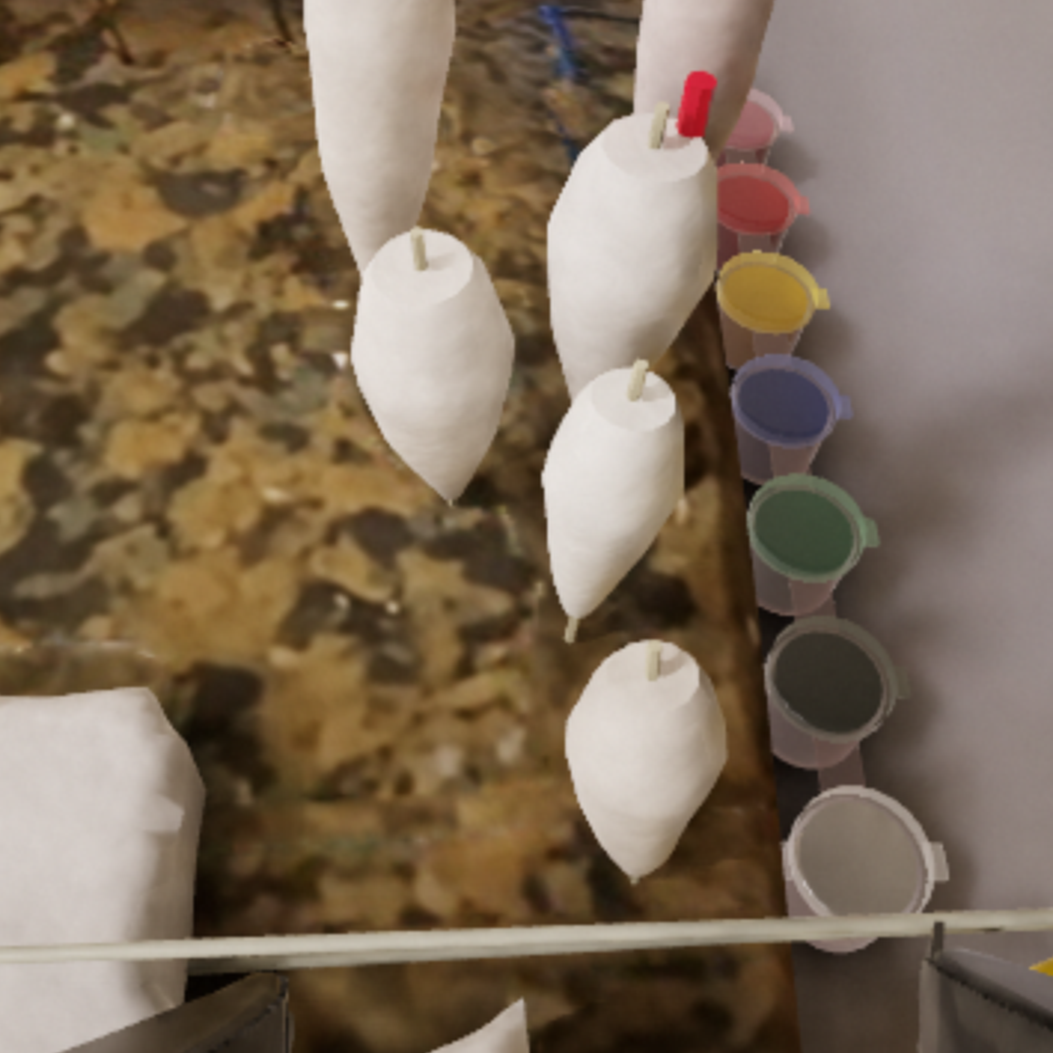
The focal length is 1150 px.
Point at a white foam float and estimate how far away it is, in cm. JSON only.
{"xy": [635, 718], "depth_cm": 11.7}
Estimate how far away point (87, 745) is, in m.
0.129
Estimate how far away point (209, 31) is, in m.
0.244
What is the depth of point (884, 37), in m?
0.363
